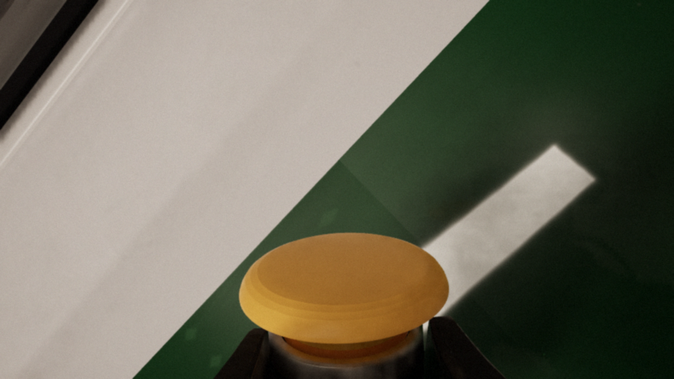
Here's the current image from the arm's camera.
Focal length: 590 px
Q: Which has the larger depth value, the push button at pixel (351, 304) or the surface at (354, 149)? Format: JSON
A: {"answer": "surface at (354, 149)"}
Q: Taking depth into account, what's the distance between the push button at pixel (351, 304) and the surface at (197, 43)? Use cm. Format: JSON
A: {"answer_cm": 25.1}
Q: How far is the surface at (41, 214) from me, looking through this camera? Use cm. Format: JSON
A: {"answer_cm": 34.6}
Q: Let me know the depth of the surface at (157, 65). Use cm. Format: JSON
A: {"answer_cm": 32.1}
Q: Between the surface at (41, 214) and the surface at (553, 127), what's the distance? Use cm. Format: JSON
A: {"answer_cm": 28.8}
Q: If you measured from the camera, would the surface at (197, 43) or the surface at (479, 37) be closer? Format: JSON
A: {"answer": "surface at (479, 37)"}
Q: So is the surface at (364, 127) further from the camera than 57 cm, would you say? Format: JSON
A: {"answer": false}
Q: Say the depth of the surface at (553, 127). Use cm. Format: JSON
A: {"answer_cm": 19.2}
